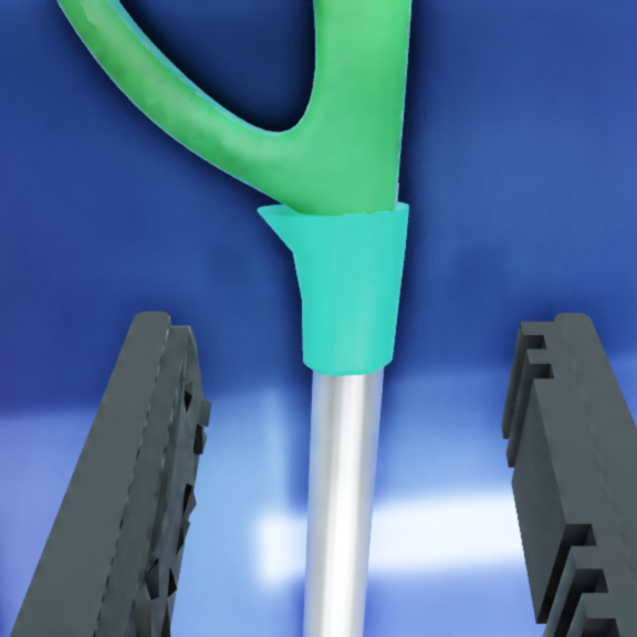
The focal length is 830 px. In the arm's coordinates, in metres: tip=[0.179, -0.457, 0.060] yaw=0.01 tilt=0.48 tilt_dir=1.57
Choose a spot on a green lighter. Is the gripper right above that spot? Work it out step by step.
Green lighter: pixel (369, 44)
Where the gripper would land: (360, 351)
Gap right in the picture ~ 0.001 m
Gap up in the picture ~ 0.035 m
Picture right, in the arm's axes = (cos(yaw), sin(yaw)) = (cos(0.01), sin(0.01)) = (1.000, 0.010)
Picture up, in the arm's axes = (-sin(yaw), cos(yaw)) = (-0.010, 1.000)
Move = gap right * picture right + gap up * picture up = 0.001 * (1.000, 0.010) + 0.035 * (-0.010, 1.000) = (0.001, 0.035) m
Target = tip + move = (0.179, -0.457) + (0.001, 0.035) = (0.180, -0.422) m
Length of the move = sqrt(0.001**2 + 0.035**2) = 0.035 m
Lined up (within 0.02 m)? 0.035 >= 0.02, so no
